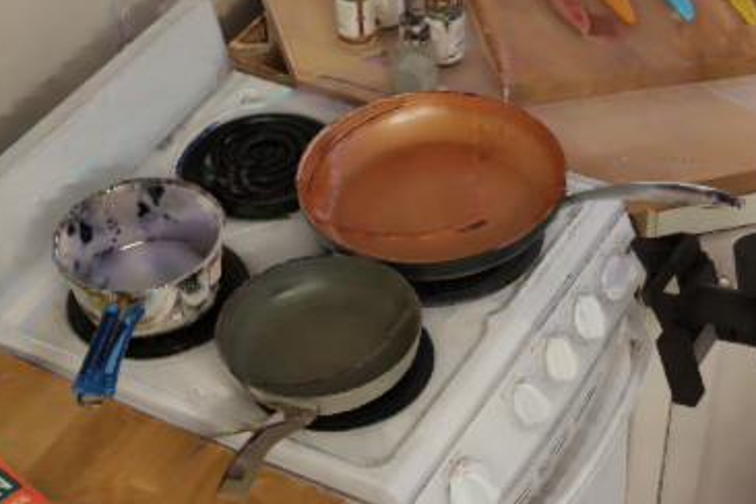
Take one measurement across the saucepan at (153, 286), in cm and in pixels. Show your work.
Physical size ≈ 14.7 cm
Opposite edges: (76, 299), (222, 275)
Size in pixels = √((222 − 76)² + (299 − 275)²) = 148 px
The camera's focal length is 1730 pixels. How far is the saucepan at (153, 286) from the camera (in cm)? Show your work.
Distance from the camera = focal length × physical size / size in pixels = 1730 × 14.7 / 148 = 171.8 cm
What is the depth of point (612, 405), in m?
2.074
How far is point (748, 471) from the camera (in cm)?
240.5
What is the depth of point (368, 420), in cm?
170.1
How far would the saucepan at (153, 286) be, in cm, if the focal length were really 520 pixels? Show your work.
Distance from the camera = focal length × physical size / size in pixels = 520 × 14.7 / 148 = 51.6 cm
